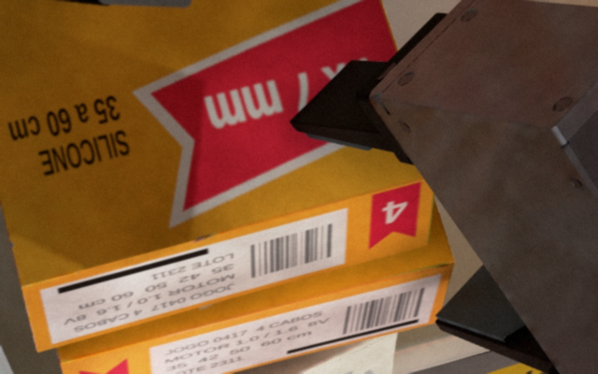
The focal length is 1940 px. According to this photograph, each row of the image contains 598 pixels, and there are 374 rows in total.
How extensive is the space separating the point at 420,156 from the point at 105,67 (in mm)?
135

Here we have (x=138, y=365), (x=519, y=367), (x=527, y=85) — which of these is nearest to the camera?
(x=527, y=85)

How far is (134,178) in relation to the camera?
612 millimetres

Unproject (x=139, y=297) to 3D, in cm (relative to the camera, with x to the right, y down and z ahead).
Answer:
(-5.2, 3.6, 62.9)

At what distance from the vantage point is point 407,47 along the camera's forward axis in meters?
0.556

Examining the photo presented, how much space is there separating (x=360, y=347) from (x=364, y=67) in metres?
0.133

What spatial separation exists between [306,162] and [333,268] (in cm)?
5.4

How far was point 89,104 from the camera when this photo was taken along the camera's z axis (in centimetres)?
62.4

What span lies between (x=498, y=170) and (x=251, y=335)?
184 mm

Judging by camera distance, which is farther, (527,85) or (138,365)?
(138,365)

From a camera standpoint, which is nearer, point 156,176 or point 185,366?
point 156,176

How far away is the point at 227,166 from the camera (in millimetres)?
614

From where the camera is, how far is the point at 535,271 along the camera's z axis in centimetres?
54.1

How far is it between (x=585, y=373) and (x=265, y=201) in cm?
11.4

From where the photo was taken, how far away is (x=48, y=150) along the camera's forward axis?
61.7 cm

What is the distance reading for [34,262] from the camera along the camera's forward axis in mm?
600

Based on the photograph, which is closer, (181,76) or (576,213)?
(576,213)

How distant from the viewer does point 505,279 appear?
0.562 metres

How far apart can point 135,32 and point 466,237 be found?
14.3cm

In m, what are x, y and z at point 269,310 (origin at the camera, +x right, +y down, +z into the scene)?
(-0.010, 0.042, 0.655)

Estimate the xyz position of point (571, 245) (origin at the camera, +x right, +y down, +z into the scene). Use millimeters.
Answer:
(72, 15, 510)

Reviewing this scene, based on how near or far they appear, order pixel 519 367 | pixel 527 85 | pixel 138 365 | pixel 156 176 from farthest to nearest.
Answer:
pixel 519 367 > pixel 138 365 > pixel 156 176 > pixel 527 85

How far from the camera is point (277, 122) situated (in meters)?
0.620
